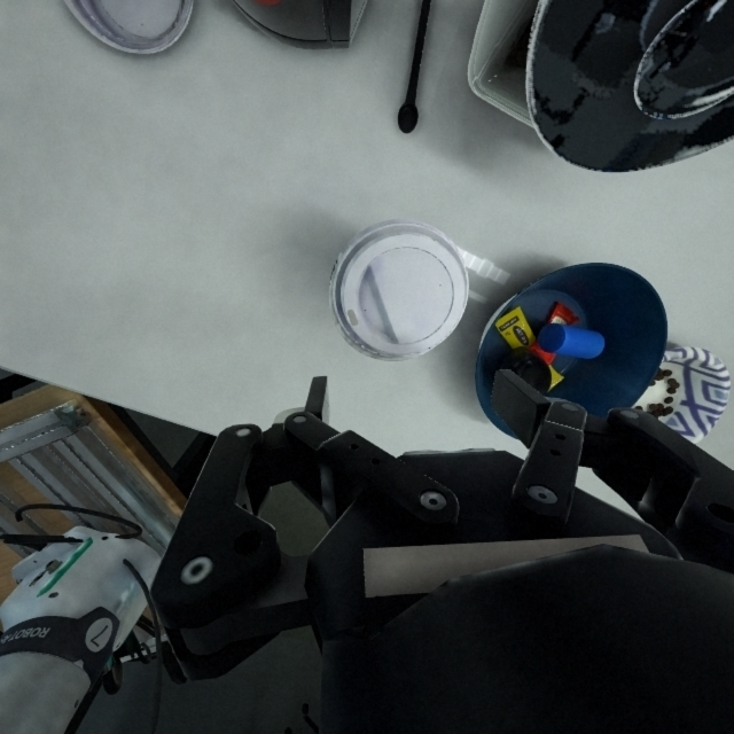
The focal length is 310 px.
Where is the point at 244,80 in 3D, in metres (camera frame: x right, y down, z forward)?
(-0.098, -0.228, 0.249)

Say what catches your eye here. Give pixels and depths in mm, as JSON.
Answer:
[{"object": "paper cup", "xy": [395, 359], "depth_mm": 223}, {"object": "black spoon", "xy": [411, 122], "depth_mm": 264}, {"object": "blue cylinder", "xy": [562, 336], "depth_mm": 295}, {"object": "yellow packet", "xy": [513, 327], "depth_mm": 326}, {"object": "black coffee grinder", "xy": [340, 20], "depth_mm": 208}, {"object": "white lid", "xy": [416, 304], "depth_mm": 197}]

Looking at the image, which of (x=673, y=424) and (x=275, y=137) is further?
(x=673, y=424)

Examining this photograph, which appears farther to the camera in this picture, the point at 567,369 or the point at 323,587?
the point at 567,369

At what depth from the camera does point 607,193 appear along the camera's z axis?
294mm

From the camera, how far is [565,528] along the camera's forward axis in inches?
2.80

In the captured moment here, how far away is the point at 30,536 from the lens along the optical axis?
17.87 inches

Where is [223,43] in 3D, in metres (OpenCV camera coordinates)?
(-0.111, -0.249, 0.240)

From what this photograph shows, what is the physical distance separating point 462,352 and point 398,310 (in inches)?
6.85

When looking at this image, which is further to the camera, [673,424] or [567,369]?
[673,424]

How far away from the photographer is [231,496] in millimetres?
79

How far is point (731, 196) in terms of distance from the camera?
301 mm

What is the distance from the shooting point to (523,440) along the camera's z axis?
5.32 inches

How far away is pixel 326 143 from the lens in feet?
0.879

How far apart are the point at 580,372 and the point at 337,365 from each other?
0.886 ft

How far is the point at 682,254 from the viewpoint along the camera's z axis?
320mm

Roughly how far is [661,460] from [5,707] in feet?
1.949

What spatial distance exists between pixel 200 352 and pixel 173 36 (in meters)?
0.250
